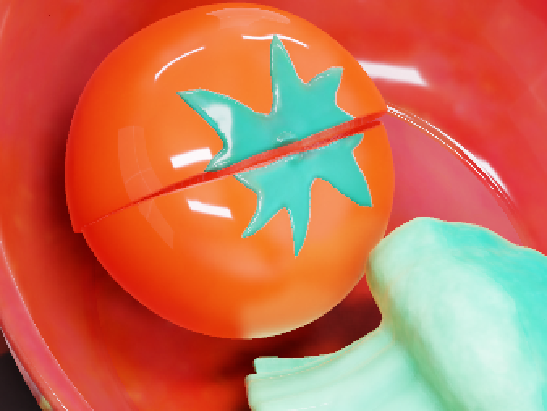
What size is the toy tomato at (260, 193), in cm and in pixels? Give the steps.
Real size: about 5.8 cm
Endpoints: (115, 48), (354, 287)
Size in the image = sqrt((354 - 115)^2 + (287 - 48)^2) = 338 px
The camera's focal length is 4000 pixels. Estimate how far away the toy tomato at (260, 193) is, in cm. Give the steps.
Distance from the camera = focal length * real size / size in the image = 4000 * 5.8 / 338 = 68.6 cm
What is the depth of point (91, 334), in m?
0.701
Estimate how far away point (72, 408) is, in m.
0.635
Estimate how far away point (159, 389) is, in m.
0.702
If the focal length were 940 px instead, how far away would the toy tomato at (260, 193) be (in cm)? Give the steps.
Distance from the camera = focal length * real size / size in the image = 940 * 5.8 / 338 = 16.1 cm
